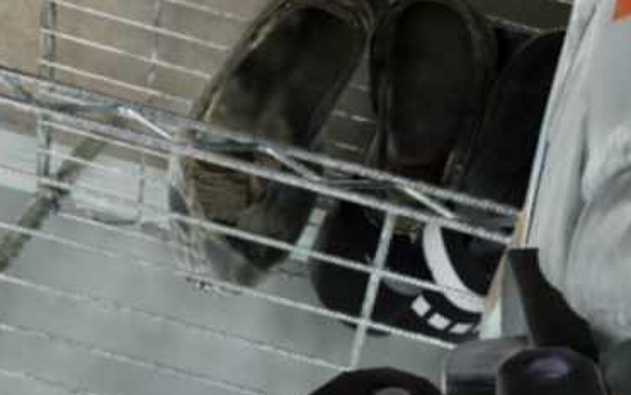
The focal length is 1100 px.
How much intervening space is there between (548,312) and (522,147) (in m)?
0.739

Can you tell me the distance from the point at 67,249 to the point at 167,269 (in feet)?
2.047

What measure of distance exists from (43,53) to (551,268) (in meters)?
0.874

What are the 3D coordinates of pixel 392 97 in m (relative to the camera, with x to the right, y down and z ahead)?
(0.063, -0.081, 0.906)

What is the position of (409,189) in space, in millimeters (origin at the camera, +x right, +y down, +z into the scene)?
(40, -3, 466)

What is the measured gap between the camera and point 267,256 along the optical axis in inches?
36.85

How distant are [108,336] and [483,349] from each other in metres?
0.896

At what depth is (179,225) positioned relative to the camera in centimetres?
93.7

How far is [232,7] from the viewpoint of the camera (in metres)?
1.079

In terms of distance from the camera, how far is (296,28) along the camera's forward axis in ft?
2.871

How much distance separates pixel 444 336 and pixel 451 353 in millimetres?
794

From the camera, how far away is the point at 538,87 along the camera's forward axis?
32.98 inches

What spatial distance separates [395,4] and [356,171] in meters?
0.391

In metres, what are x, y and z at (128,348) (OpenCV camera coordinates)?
(-0.164, 0.133, 0.997)

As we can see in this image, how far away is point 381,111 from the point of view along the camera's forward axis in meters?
0.868

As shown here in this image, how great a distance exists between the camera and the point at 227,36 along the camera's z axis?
1.097 metres

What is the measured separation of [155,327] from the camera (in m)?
1.023

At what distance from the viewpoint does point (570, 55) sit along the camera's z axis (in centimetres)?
17.5
